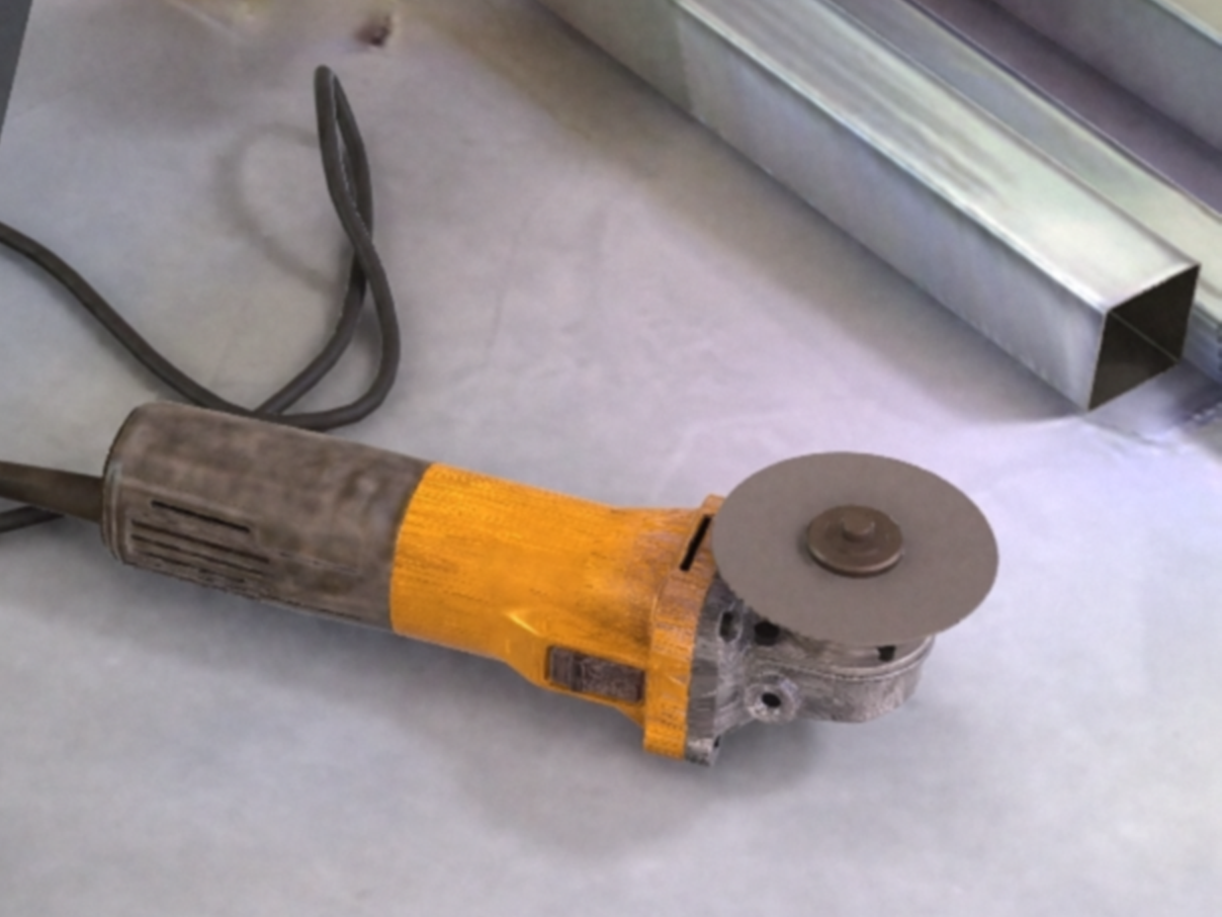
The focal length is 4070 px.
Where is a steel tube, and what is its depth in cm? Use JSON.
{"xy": [1036, 256], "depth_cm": 139.4}
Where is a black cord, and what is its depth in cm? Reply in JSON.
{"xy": [330, 104], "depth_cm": 145.7}
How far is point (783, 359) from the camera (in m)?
1.422
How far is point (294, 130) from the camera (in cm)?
150.8
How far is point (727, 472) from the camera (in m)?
1.376
